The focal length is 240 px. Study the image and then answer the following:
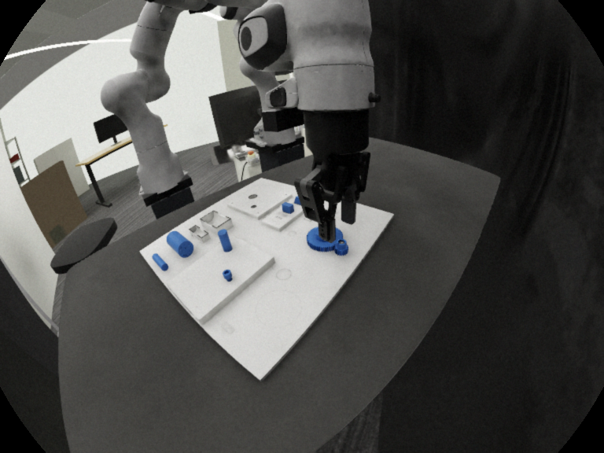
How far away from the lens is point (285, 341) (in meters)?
0.256

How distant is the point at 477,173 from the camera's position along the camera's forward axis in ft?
2.036

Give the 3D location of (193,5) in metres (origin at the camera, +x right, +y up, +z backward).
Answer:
(-0.250, 0.511, -0.332)

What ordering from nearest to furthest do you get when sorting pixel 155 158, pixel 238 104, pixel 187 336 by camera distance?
pixel 187 336
pixel 155 158
pixel 238 104

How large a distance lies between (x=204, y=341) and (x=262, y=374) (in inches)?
3.74

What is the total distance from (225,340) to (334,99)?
0.297 metres

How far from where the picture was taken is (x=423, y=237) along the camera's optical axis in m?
0.395

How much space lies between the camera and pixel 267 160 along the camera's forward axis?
94.9 centimetres

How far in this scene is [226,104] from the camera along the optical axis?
1.304 m

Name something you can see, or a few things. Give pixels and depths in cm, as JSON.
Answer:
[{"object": "large blue cylinder", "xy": [177, 238], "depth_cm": 39.0}]

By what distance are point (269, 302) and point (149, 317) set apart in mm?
197

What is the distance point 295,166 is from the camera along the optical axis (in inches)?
28.65

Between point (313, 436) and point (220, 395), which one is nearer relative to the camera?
point (313, 436)

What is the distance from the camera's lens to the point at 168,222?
1.697 ft

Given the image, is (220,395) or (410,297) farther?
(410,297)

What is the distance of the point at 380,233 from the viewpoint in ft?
1.331

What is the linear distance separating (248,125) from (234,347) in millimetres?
1475

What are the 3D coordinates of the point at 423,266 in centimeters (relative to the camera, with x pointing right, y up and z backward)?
(19.4, -6.4, -33.9)
